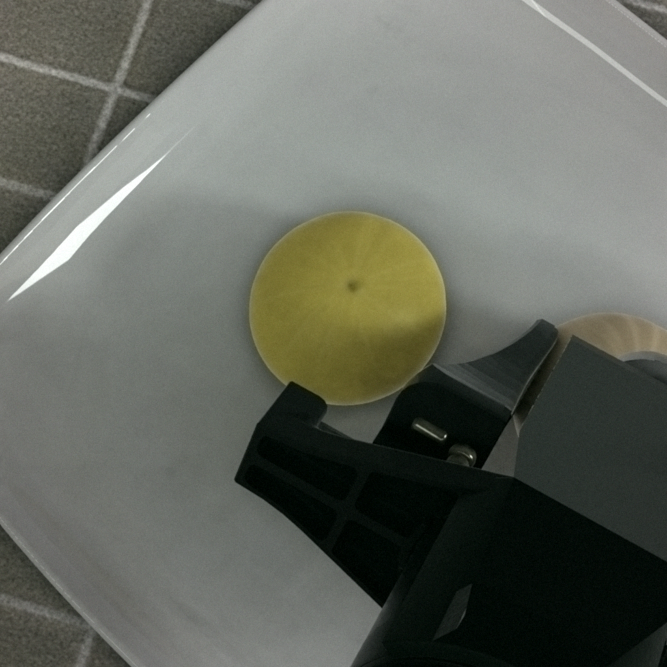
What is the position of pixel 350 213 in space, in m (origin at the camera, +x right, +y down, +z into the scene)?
(0.005, -0.033, 0.401)

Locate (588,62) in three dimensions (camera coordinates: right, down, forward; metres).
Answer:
(0.078, -0.083, 0.443)

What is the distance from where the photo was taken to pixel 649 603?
9.85 inches

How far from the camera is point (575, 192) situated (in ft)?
1.43

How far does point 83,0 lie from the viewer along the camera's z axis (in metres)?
0.45

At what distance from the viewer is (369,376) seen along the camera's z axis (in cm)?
38.7

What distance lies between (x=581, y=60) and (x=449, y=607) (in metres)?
0.22

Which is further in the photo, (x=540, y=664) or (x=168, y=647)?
(x=168, y=647)

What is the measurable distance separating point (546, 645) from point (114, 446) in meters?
0.18

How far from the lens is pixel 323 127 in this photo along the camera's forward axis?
1.436 ft

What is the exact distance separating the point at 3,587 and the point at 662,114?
0.24m

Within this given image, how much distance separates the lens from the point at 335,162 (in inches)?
17.11

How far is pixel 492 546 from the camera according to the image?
25.4 cm

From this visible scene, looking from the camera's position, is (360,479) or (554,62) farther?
(554,62)

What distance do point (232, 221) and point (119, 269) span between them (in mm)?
36

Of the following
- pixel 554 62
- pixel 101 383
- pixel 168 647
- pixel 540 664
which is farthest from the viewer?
pixel 554 62

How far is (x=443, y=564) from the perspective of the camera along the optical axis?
287 millimetres
